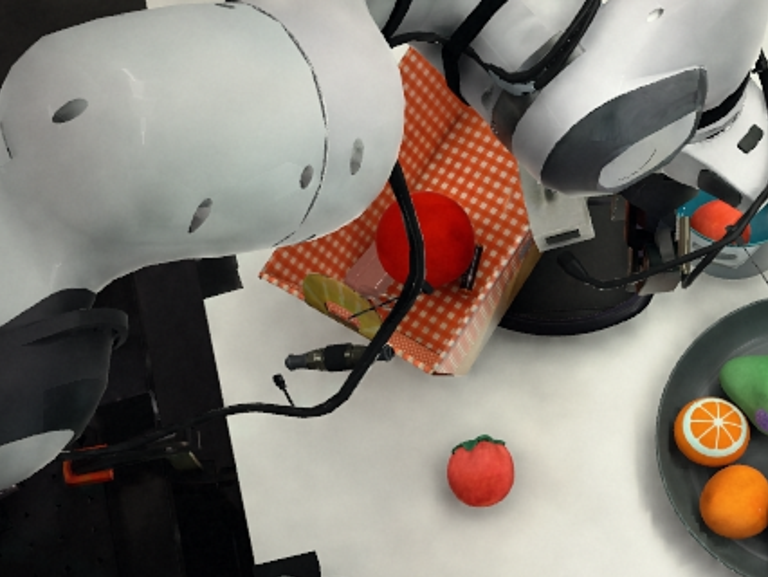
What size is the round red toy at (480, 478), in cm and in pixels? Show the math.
Physical span ≈ 5.5 cm
Edges: (480, 436), (480, 506)
Span in the image = 506 - 436 = 70 px
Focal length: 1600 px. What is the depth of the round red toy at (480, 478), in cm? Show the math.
Distance from the camera = focal length * physical span / span in the image = 1600 * 5.5 / 70 = 125.7 cm
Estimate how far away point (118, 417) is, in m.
1.29
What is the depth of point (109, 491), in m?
1.27
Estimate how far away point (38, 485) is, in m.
1.26
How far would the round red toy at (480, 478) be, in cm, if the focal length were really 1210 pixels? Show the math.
Distance from the camera = focal length * physical span / span in the image = 1210 * 5.5 / 70 = 95.1 cm
